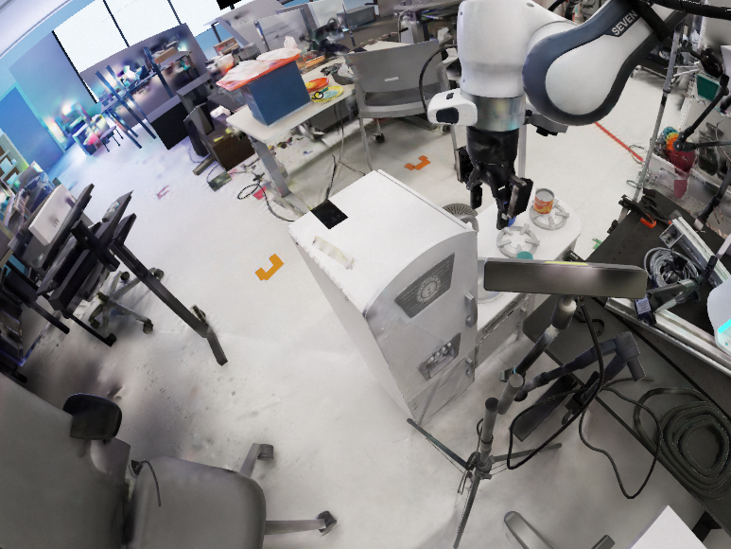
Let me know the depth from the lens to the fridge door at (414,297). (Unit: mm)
636 mm

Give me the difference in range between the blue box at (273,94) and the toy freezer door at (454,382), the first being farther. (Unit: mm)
536 mm

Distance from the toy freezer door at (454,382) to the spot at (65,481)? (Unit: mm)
1200 mm

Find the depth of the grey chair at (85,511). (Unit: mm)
653 mm

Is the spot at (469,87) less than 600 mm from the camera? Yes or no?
yes

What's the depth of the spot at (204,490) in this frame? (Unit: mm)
808 mm

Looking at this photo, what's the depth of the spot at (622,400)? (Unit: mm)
502 mm

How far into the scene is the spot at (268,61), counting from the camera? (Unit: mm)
1683 mm

